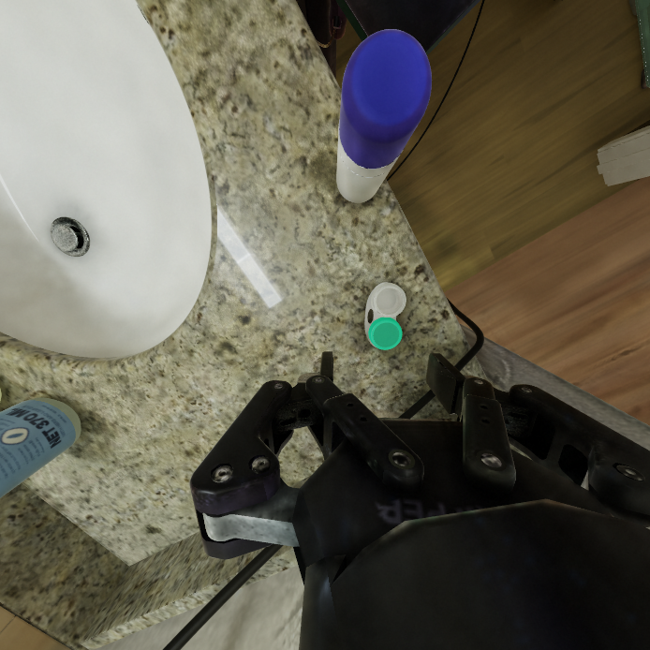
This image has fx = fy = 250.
The range from the camera to the white bottle near (354, 181) is 157 mm.
Measured in 3D, the distance from the sink drain stopper near (61, 240) to the blue soap bottle near (12, 447) is 300 mm.
The distance of point (598, 71) from the white bottle near (354, 181) is about 1388 mm.
In this photo, of the blue soap bottle near (12, 447) and point (566, 37), the one closer to the camera is the blue soap bottle near (12, 447).
